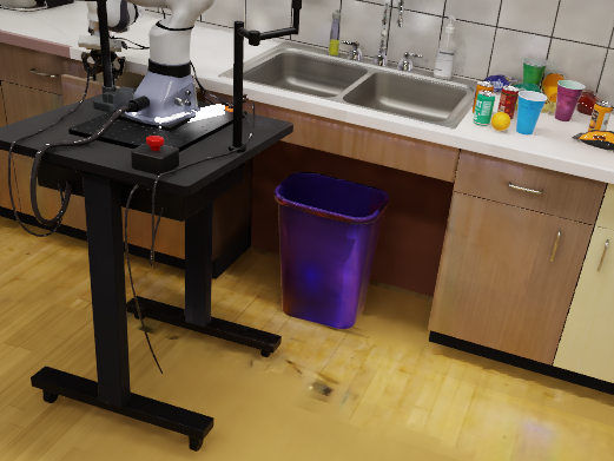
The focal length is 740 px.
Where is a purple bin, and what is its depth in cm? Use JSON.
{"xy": [319, 281], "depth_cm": 274.0}
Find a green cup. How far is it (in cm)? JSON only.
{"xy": [533, 65], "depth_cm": 264.5}
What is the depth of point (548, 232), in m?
2.386
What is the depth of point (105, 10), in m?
2.060
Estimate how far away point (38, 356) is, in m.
2.518
